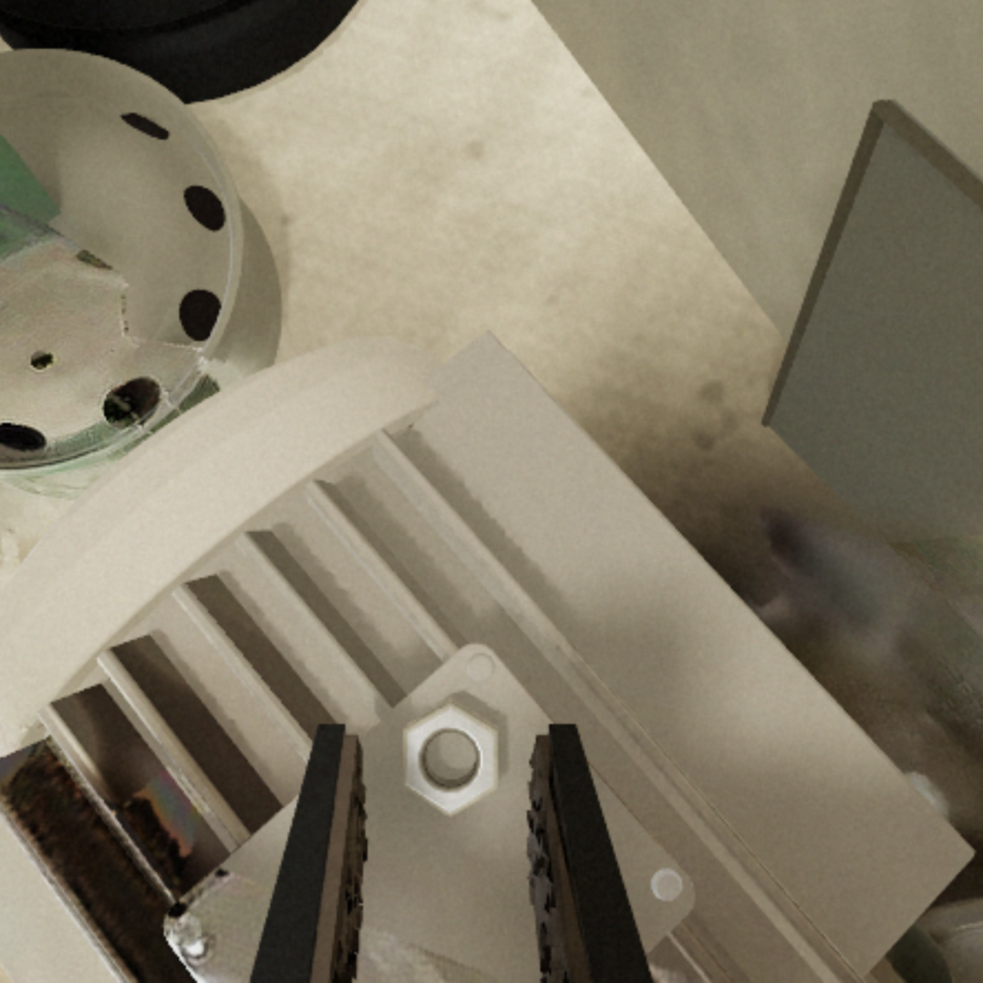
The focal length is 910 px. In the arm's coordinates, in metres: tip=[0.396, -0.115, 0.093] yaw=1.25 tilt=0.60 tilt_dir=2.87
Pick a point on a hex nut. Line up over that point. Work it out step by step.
Hex nut: at (479, 736)
Going straight down, the gripper lands at: (448, 777)
Offset right in the picture ≈ 0.006 m
Offset up in the picture ≈ 0.007 m
Picture right, in the arm's axes = (cos(yaw), sin(yaw)) = (cos(1.25), sin(1.25)) = (0.315, 0.949)
Picture up, in the arm's axes = (-sin(yaw), cos(yaw)) = (-0.949, 0.315)
Move = offset right · picture right + offset up · picture up = 0.006 · (0.315, 0.949) + 0.007 · (-0.949, 0.315) = (-0.005, 0.008) m
New position = tip + move = (0.396, -0.115) + (-0.005, 0.008) = (0.391, -0.107) m
Length of the move = √((-0.005)² + 0.008²) = 0.009 m
Lined up to begin with (within 0.02 m)? 0.009 < 0.02, so yes
